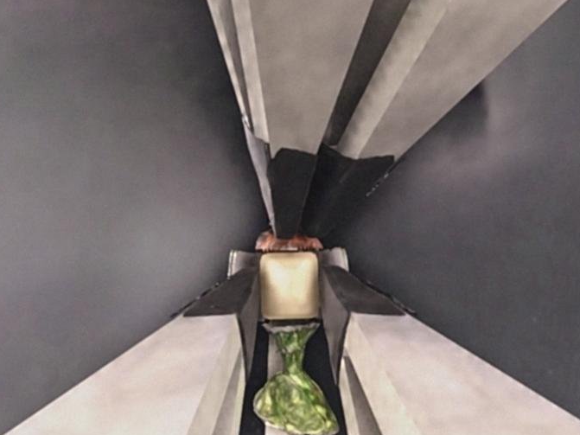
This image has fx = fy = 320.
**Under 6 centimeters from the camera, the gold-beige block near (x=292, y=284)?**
No.

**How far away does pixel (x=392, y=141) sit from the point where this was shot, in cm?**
6.6 centimeters.

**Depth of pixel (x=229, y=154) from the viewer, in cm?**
10.0 centimeters.

